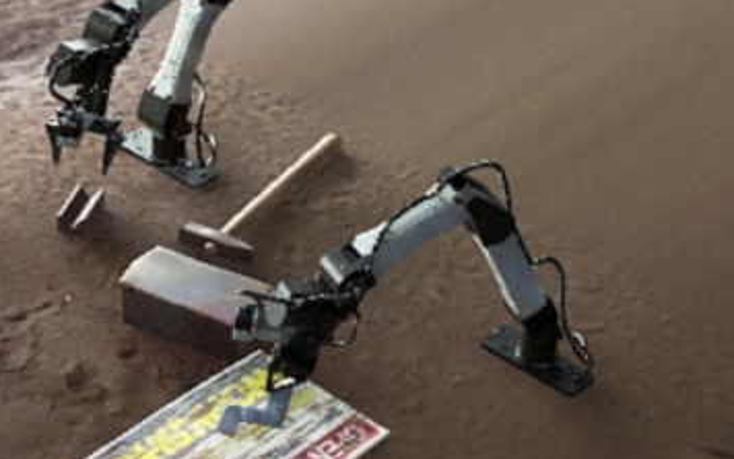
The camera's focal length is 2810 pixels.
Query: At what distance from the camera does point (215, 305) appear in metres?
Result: 4.67 m.
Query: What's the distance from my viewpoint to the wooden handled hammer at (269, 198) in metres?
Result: 5.03 m.
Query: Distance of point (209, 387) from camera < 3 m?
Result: No.
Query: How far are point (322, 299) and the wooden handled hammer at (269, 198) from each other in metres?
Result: 0.72 m.
